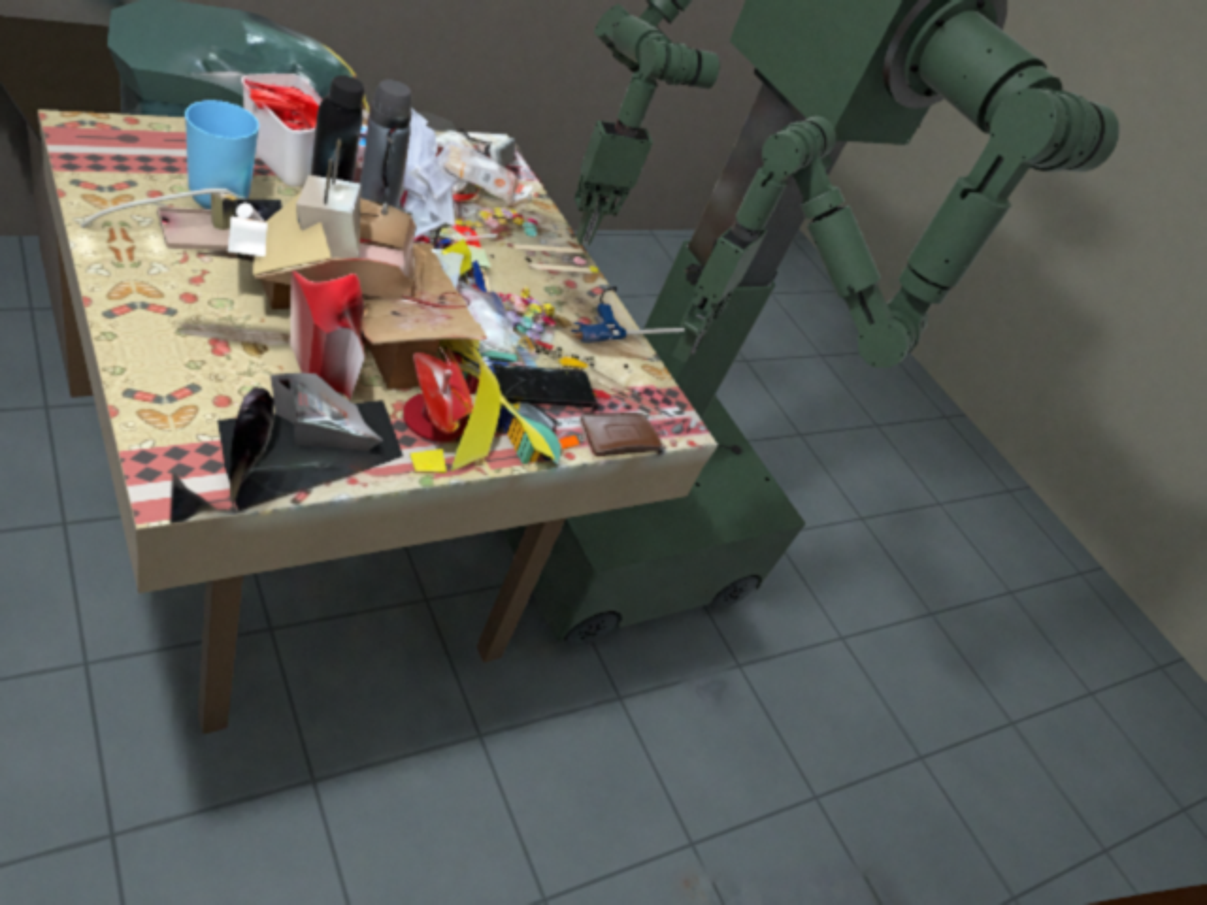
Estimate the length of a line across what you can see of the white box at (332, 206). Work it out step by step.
True size ≈ 10.1 cm
Edges: (298, 224), (359, 193)
Size in pixels = sqrt((359 - 298)^2 + (224 - 193)^2) = 68 px
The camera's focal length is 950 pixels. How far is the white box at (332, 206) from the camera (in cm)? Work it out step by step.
Depth = focal length * true size / size in pixels = 950 * 10.1 / 68 = 141.1 cm
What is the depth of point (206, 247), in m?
1.437
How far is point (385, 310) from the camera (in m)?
1.353
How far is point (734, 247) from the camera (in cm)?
130.6
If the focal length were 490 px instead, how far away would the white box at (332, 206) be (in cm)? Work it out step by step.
Depth = focal length * true size / size in pixels = 490 * 10.1 / 68 = 72.8 cm
